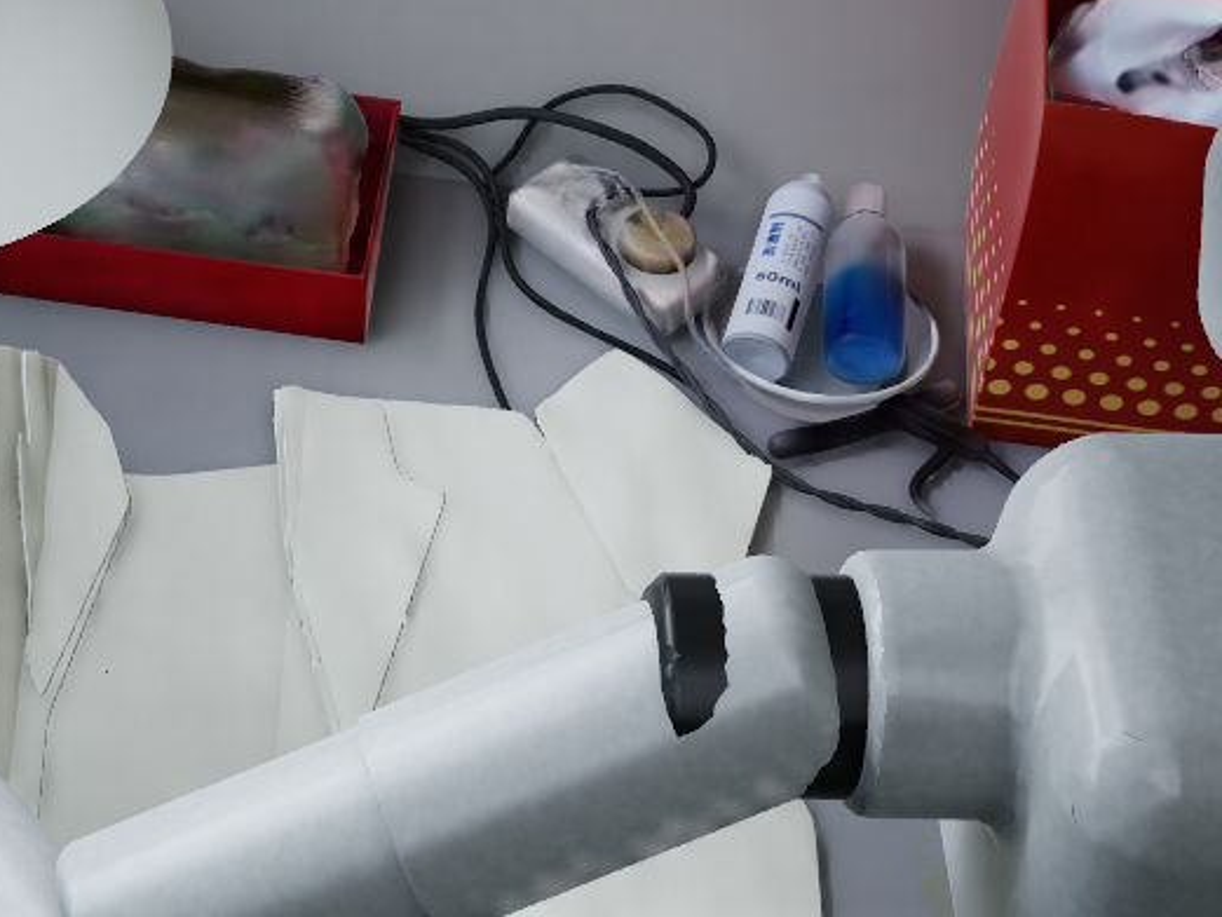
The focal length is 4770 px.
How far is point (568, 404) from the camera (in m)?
2.543
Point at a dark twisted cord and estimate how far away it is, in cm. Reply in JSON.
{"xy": [941, 528], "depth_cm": 251.2}
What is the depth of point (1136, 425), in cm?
254.5
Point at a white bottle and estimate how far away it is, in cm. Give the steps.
Location: (751, 329)
Edge pixels: (748, 263), (816, 285)
Apparent size = sqrt((816 - 748)^2 + (285 - 263)^2) = 71 px
Physical size ≈ 3.9 cm
Depth = focal length * physical size / apparent size = 4770 * 3.9 / 71 = 262.0 cm
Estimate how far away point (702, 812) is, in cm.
174.6
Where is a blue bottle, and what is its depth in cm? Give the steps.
Location: (873, 303)
Edge pixels: (863, 211), (863, 384)
Apparent size = 384 - 211 = 173 px
Physical size ≈ 9.9 cm
Depth = focal length * physical size / apparent size = 4770 * 9.9 / 173 = 273.0 cm
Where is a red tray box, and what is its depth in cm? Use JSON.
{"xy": [240, 301], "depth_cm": 255.2}
